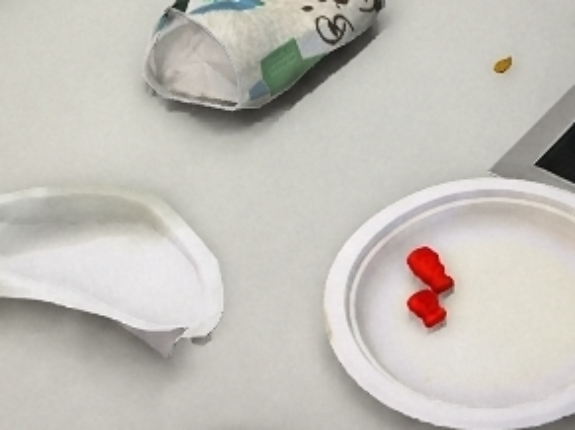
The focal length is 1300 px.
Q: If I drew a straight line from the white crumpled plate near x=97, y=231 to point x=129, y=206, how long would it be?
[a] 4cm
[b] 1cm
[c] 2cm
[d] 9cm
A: c
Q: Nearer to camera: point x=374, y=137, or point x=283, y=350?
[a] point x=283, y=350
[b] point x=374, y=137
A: a
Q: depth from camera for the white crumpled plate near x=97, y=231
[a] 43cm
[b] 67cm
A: b
